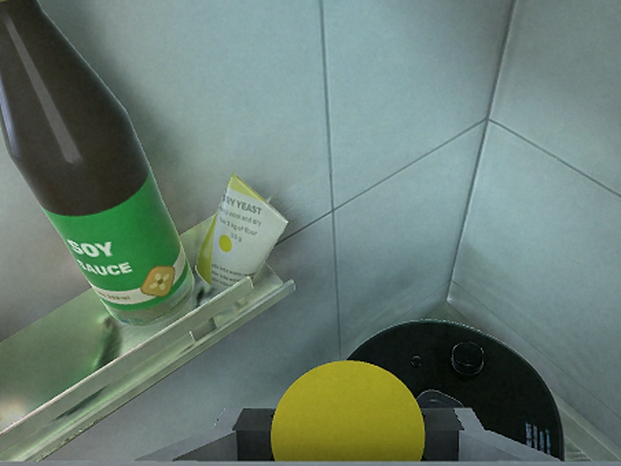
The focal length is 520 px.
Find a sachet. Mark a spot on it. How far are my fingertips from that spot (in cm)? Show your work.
Where the fingertips would meet: pixel (348, 431), depth ≈ 14.4 cm
Sachet: pixel (231, 230), depth ≈ 32.9 cm
Ahead = object depth - fingertip depth = 32.9 - 14.4 = 18.5 cm
Right of the fingertips ≈ -7.5 cm
Down from the fingertips ≈ -6.8 cm
Total distance = √(ahead² + right² + down²) = √(18.5² + (-7.5)² + (-6.8)²) = 21.1 cm
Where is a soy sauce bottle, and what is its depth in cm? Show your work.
Position in the image: (78, 128)
Opposite edges: (31, 192), (133, 129)
Apparent span = √((133 - 31)² + (192 - 129)²) = 120 px
Real span ≈ 5.6 cm
Distance from the camera = focal length · real span / apparent span = 520 · 5.6 / 120 = 24.3 cm
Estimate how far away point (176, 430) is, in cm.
55.8
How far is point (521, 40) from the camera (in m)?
0.51
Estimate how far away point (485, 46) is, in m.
0.50
